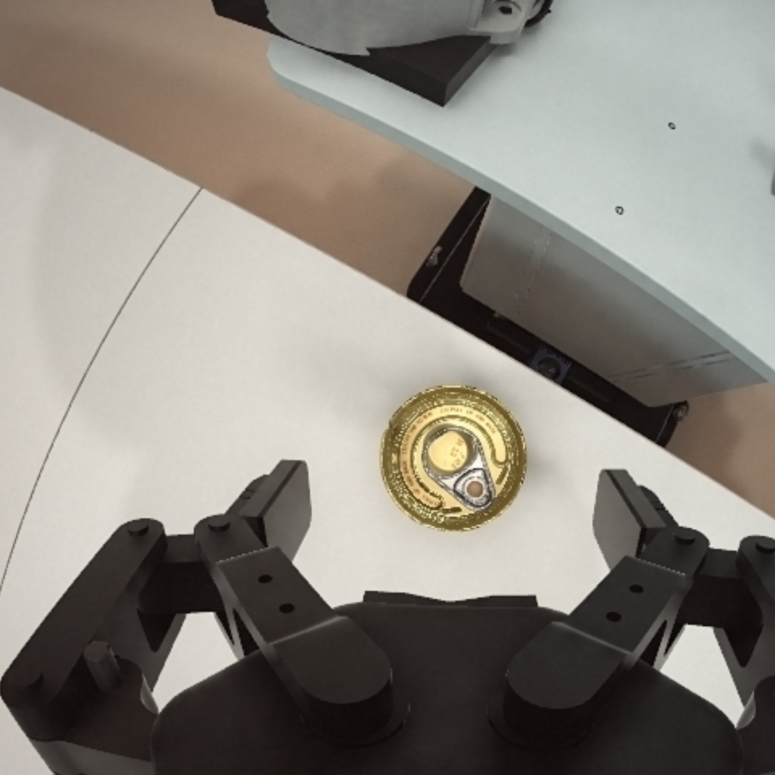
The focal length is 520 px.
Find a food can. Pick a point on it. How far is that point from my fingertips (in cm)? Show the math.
Where the fingertips would meet: pixel (452, 487), depth: about 15.3 cm
Food can: pixel (448, 486), depth: about 18.1 cm
Forward = object depth - fingertip depth = 18.1 - 15.3 = 2.8 cm
Right of the fingertips: about -0.2 cm
Down from the fingertips: about 0.5 cm
Total distance = sqrt(forward^2 + right^2 + down^2) = sqrt(2.8^2 + (-0.2)^2 + 0.5^2) = 2.9 cm
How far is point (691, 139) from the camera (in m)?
0.270
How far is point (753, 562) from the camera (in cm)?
9.1
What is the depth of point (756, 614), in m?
0.094
